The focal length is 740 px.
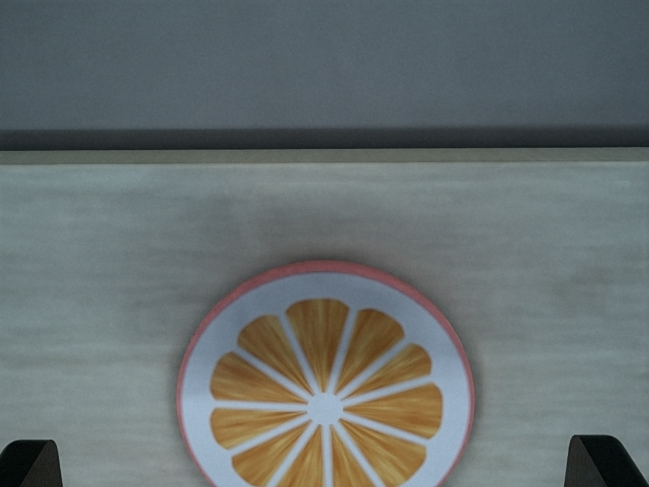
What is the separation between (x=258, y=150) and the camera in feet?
0.49

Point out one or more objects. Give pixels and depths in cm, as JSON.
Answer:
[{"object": "orange slice", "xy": [248, 392], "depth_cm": 14.5}]

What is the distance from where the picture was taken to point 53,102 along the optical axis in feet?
0.50

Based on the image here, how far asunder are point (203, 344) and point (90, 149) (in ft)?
0.16

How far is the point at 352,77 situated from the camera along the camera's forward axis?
0.15m

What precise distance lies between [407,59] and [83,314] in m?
0.08

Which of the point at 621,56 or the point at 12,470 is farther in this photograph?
the point at 621,56

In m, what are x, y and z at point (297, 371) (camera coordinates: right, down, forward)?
(-0.005, 0.025, 0.143)

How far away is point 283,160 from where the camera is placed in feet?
0.46

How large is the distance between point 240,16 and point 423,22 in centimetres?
3.6

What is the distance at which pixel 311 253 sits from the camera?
0.14 m

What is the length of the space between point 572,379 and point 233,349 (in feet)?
0.22

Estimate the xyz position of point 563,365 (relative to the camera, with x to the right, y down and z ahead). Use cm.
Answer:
(4.7, 2.4, 14.7)

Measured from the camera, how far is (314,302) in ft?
0.46

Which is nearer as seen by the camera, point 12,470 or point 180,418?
point 12,470

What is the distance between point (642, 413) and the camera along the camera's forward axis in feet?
0.49

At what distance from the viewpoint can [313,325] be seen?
140 millimetres
